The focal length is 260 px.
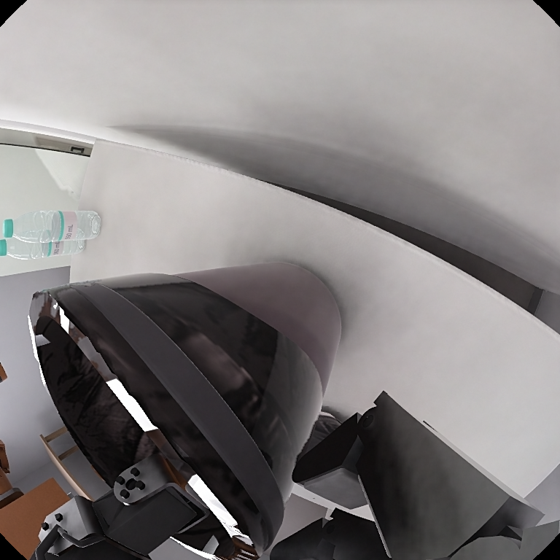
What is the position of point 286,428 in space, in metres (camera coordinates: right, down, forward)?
(0.003, 0.067, 0.104)

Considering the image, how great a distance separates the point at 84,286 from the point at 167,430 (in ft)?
0.241

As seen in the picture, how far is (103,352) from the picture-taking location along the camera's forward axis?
0.219ft

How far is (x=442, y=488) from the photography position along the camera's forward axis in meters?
0.032

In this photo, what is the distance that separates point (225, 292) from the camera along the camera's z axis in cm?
14.7

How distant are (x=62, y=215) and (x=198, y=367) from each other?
49.7cm

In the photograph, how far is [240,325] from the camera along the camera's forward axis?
4.79 inches

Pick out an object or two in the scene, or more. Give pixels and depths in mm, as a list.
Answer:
- purple bin [231,445]: 71 mm
- clear bottle [41,221]: 315 mm

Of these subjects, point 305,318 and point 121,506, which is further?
point 305,318

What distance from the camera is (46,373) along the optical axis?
0.130 m

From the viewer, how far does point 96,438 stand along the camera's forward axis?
0.511 ft

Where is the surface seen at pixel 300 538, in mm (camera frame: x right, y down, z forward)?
(10, 127, 82)

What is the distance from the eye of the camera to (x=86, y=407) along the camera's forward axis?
6.31 inches

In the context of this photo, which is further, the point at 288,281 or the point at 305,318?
the point at 288,281

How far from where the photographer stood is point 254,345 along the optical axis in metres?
0.118

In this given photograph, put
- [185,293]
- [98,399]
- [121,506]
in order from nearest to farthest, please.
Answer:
[121,506] → [185,293] → [98,399]

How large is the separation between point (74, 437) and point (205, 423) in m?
0.187

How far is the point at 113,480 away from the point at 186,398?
0.610 ft
